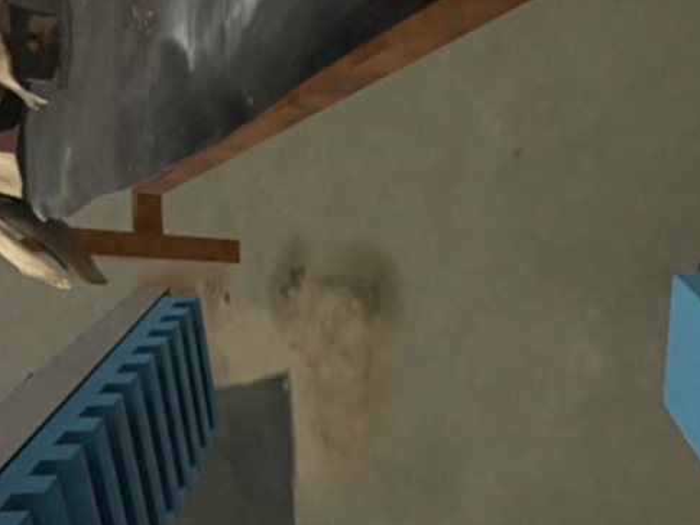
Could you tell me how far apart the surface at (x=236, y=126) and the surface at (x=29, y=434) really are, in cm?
44.1 cm.
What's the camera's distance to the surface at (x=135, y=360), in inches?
2.7 in.
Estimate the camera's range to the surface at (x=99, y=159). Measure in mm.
675 mm.
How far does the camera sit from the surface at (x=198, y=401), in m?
0.082 m.
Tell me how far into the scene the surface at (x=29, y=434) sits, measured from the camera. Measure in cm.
5.6 cm.
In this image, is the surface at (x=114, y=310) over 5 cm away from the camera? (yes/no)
Yes.
